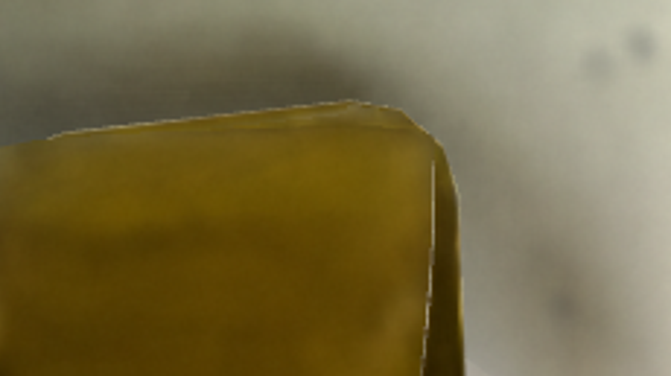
estimated depth of point (158, 374) = 88 mm
range point (112, 185) to point (293, 129) = 14 mm
point (293, 129) depth (from camera) = 102 mm
camera-to-point (91, 237) distance = 94 mm
